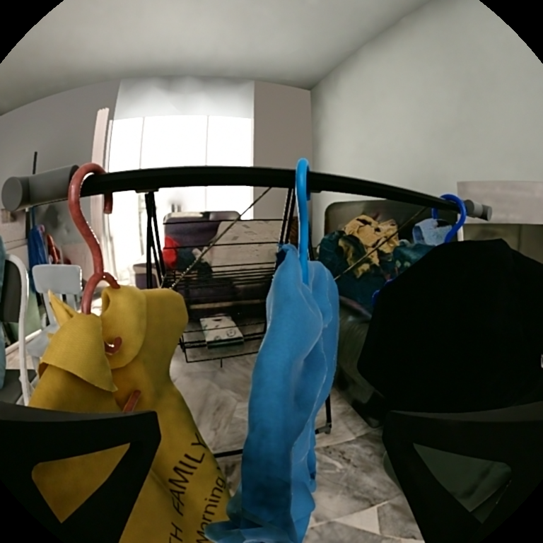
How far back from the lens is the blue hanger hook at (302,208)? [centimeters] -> Approximately 17.0 cm.
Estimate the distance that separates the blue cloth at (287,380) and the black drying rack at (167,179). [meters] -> Approximately 0.141 m.
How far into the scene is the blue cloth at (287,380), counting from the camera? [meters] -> Approximately 0.091 m.
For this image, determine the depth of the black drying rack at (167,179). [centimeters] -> Approximately 13.9 cm.
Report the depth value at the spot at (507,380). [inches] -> Approximately 6.7 in.
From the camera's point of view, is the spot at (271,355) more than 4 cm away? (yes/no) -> Yes.
